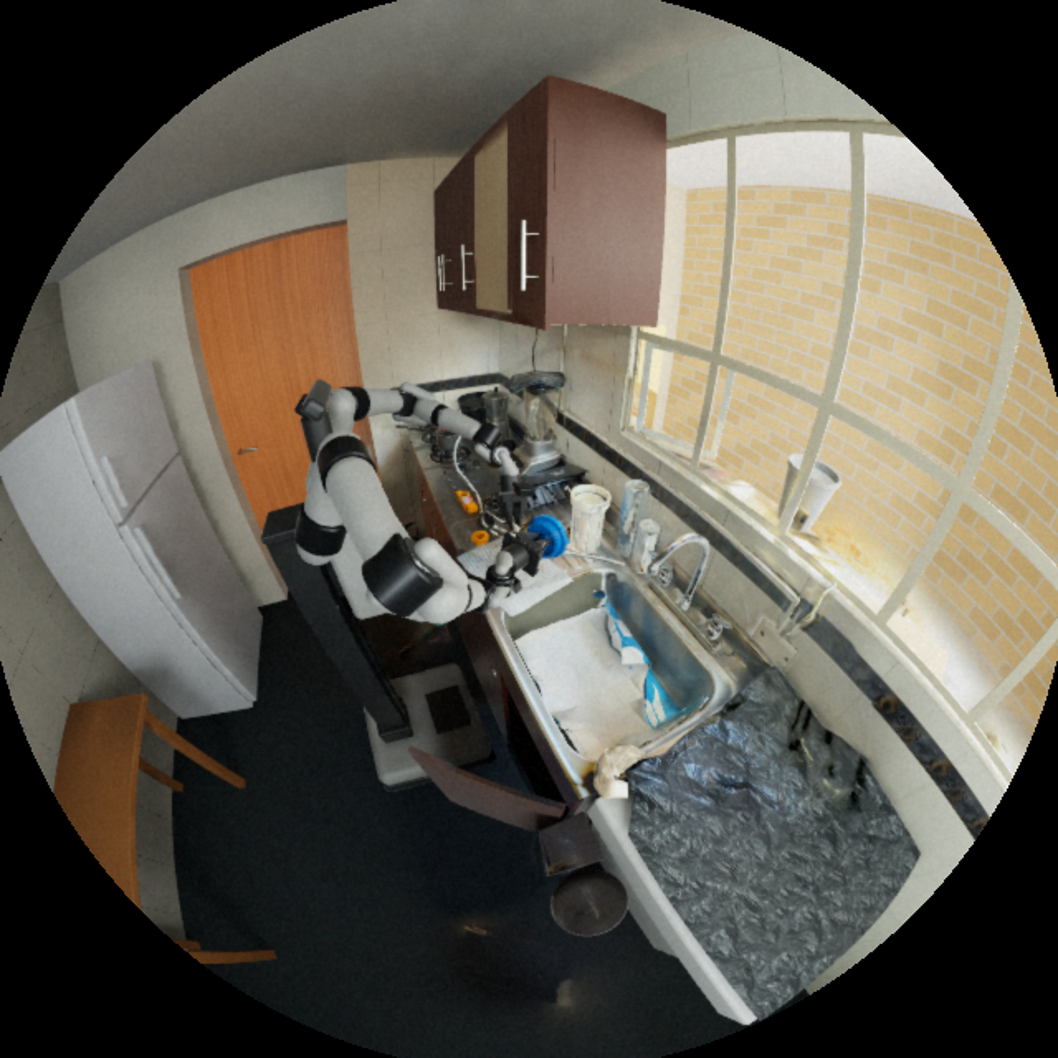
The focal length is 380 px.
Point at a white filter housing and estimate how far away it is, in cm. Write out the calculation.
Location: (582, 498)
Opposite edges: (590, 484), (590, 553)
Size in pixels = 553 - 484 = 69 px
True size ≈ 20.2 cm
Depth = focal length · true size / size in pixels = 380 · 20.2 / 69 = 111.2 cm
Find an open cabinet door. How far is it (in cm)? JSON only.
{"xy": [511, 792], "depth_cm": 70.2}
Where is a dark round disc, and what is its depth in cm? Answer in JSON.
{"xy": [597, 901], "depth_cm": 58.1}
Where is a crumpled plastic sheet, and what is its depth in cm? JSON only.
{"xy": [802, 852], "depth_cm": 39.0}
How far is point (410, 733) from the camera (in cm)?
126.6
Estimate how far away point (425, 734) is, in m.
1.302
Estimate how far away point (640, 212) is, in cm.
59.7
